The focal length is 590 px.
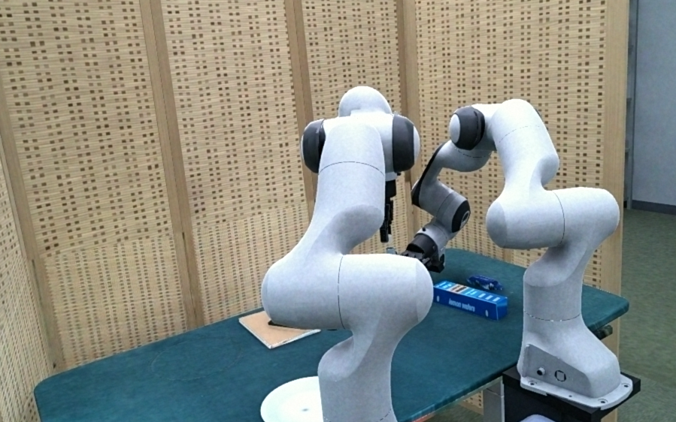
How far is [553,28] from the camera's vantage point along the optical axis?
1.727 meters

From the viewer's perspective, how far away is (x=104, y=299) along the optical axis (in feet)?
5.500

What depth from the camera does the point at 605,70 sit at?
164.0cm

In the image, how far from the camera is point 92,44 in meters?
1.570

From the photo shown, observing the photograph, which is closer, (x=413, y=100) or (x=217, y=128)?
(x=217, y=128)

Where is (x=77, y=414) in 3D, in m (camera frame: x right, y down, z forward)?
(-0.560, 0.440, 1.265)

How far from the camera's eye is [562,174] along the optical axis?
1812 millimetres

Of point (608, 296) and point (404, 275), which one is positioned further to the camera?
point (608, 296)

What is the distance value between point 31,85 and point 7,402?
768mm

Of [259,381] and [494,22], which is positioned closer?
[259,381]

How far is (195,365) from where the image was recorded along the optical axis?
143.4 centimetres

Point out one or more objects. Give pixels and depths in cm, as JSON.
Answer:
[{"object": "blue wafer box", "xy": [445, 291], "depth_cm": 162.7}, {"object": "brown notebook", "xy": [268, 336], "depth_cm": 152.9}]

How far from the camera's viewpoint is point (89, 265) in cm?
163.6

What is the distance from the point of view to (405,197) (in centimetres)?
229.1

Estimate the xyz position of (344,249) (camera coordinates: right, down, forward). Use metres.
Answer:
(0.009, 0.060, 0.913)

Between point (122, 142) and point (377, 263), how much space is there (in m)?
1.089

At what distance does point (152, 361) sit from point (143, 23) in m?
0.925

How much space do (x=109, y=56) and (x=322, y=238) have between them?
1.057m
